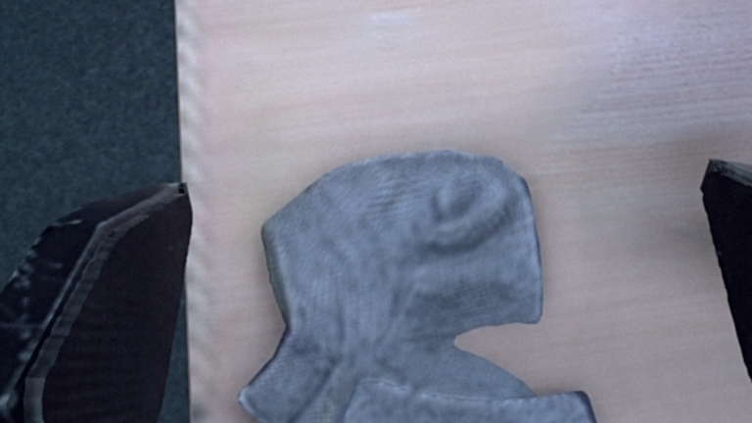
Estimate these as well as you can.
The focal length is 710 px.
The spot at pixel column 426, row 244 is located 2.6 in from the end effector's fingertips.
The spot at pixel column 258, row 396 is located 3.5 in from the end effector's fingertips.
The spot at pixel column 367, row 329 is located 2.8 in from the end effector's fingertips.
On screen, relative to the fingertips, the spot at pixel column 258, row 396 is lower.
